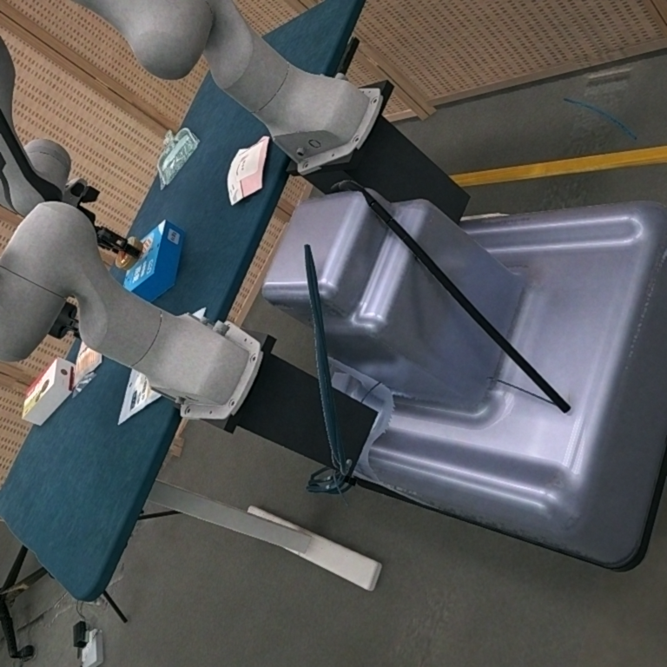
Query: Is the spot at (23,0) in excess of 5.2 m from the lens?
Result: no
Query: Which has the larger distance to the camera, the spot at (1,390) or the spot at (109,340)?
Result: the spot at (1,390)
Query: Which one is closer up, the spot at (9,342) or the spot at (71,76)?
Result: the spot at (9,342)
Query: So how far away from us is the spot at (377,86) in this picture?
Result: 1.25 m
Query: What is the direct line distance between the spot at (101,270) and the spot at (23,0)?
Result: 1.52 m
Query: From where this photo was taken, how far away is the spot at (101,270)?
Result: 1.07 m
